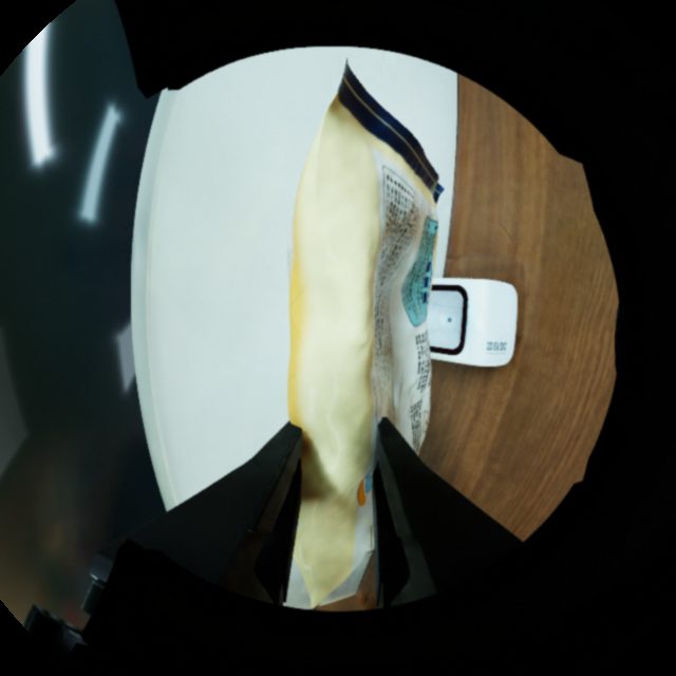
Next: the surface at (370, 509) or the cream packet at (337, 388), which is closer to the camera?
The cream packet at (337, 388)
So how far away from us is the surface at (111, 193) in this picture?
22.3 cm
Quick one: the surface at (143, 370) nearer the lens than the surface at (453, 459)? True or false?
True
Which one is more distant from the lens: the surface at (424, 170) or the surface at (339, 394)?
The surface at (424, 170)
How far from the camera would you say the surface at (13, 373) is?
20.6 cm
